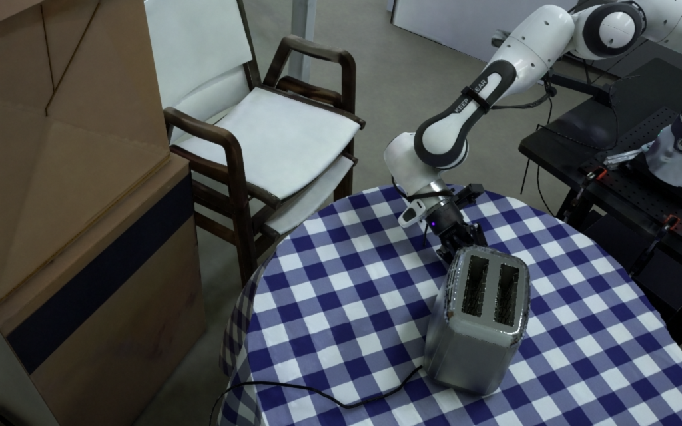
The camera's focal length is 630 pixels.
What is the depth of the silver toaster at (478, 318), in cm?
119.0
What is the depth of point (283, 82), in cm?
207.9
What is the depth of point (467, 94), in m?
1.26
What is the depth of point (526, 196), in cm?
270.8
